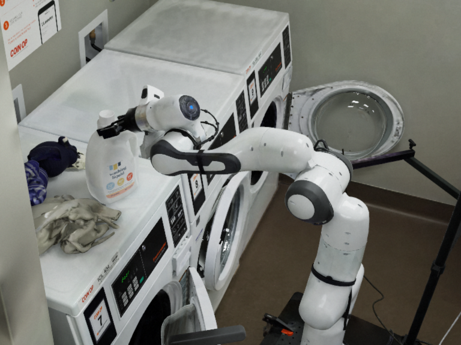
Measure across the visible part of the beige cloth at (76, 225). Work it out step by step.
True size ~ 15.5 cm
Opposite edges: (76, 199), (77, 253)
Apparent size = sqrt((77 - 76)**2 + (253 - 199)**2) = 54 px
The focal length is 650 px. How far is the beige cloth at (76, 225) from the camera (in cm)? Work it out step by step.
Distance = focal length * true size / apparent size = 650 * 15.5 / 54 = 186.6 cm
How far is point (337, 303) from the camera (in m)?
1.630
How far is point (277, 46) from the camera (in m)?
3.080
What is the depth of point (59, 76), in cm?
288.9
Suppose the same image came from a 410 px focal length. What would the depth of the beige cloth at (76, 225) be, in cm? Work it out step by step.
Distance = focal length * true size / apparent size = 410 * 15.5 / 54 = 117.7 cm
